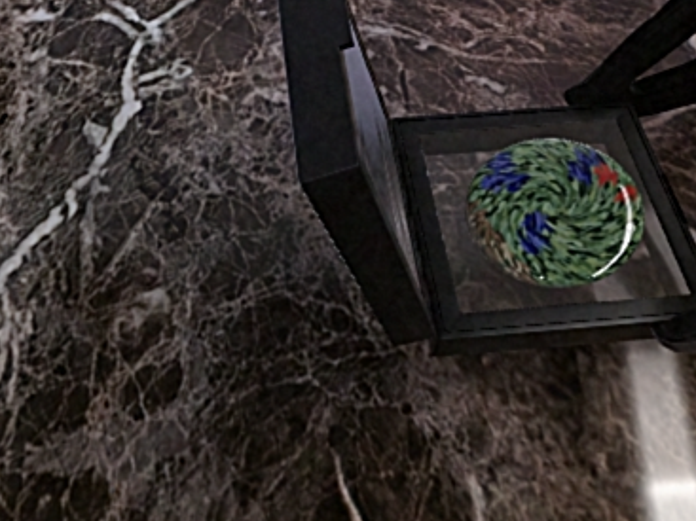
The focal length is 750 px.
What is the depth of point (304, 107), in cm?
12.5
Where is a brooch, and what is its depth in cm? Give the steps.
Location: (581, 222)
Endpoints: (498, 151), (616, 268)
Span in the image = √((616 − 498)² + (268 − 151)²) = 166 px
True span ≈ 4.3 cm
Distance from the camera = focal length × true span ÷ span in the image = 750 × 4.3 ÷ 166 = 19.4 cm
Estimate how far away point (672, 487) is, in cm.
19.4
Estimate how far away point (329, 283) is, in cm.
23.1
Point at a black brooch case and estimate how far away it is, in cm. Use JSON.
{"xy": [363, 203], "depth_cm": 12.4}
